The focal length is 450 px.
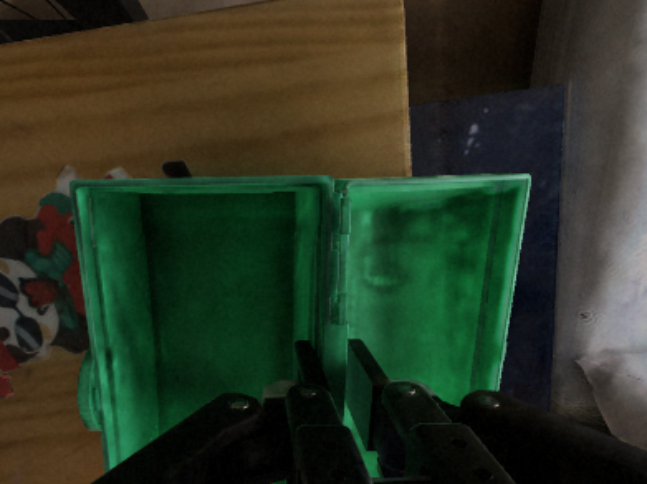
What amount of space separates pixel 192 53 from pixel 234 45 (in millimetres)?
18

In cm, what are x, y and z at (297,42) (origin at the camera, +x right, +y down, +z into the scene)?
(-1.4, -8.2, 20.4)

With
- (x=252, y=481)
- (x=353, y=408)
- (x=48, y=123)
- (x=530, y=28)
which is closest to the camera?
(x=252, y=481)

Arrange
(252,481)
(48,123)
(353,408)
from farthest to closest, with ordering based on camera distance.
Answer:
(48,123), (353,408), (252,481)

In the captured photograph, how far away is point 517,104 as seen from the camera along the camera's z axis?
77.7 centimetres

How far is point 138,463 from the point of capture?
3.20 inches

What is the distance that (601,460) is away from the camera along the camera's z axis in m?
0.098

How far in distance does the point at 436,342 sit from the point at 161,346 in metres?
0.121

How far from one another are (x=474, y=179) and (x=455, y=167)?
2.094 feet

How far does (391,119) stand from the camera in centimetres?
21.5

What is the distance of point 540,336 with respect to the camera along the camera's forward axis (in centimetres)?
84.2

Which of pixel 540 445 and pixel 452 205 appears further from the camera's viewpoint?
pixel 452 205

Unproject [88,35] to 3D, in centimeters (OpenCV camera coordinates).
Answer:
(-10.0, -8.6, 18.8)

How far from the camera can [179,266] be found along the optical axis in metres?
0.188

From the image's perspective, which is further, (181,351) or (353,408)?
(181,351)

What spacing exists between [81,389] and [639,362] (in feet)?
3.382

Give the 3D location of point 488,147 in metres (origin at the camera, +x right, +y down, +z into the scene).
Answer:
(0.243, -0.137, 0.779)

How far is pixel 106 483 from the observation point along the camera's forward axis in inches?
2.95

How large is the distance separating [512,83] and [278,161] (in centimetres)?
114.9

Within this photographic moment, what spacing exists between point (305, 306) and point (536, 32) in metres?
1.247

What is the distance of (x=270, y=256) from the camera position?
19.3 cm

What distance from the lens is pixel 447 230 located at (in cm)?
19.7

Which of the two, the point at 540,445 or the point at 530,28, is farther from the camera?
the point at 530,28
